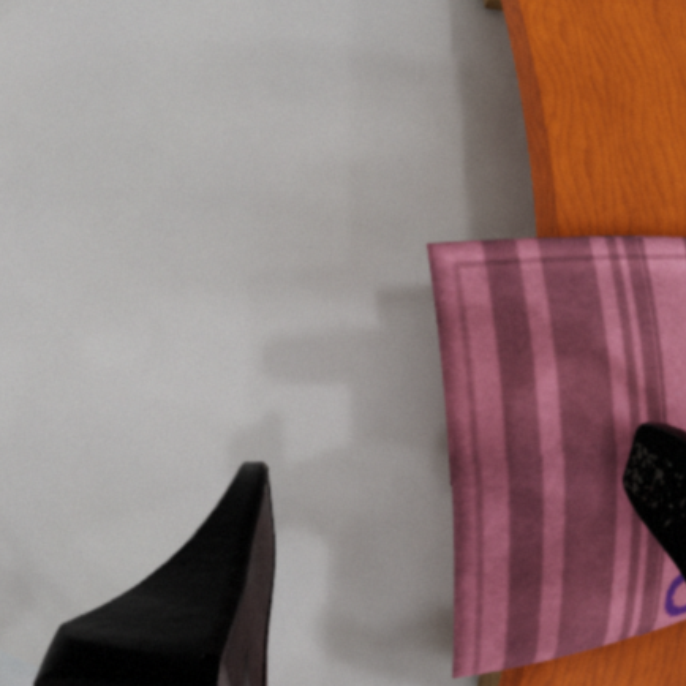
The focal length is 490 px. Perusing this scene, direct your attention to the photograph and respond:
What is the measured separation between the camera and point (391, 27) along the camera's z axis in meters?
0.269

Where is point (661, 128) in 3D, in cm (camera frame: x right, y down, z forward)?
(13.3, -8.7, 15.8)

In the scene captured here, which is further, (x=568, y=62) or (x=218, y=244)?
(x=218, y=244)

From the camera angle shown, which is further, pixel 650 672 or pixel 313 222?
pixel 313 222

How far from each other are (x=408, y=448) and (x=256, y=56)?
0.248 metres

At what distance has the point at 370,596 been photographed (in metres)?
0.235

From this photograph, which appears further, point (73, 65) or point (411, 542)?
point (73, 65)

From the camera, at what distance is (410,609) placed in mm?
234

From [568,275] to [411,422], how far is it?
4.87 inches

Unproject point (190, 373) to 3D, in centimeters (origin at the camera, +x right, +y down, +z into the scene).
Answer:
(-7.9, 1.6, 24.6)

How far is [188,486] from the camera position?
0.787 feet

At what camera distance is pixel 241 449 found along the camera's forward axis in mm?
242

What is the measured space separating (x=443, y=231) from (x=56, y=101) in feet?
0.879

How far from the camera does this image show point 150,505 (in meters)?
0.238

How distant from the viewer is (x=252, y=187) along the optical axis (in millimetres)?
256

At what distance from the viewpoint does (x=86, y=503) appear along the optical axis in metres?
0.238

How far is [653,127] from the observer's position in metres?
0.158

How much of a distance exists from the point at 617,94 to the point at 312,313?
17.9 cm

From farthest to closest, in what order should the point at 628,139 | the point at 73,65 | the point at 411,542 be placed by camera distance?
the point at 73,65 → the point at 411,542 → the point at 628,139

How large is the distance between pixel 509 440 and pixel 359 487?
0.119 metres

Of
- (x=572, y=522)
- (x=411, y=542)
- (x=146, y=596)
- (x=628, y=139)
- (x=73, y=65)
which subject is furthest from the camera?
(x=73, y=65)

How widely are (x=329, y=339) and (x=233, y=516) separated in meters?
0.169

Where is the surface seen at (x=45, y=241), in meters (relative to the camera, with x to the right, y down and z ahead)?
(-0.179, -0.064, 0.253)
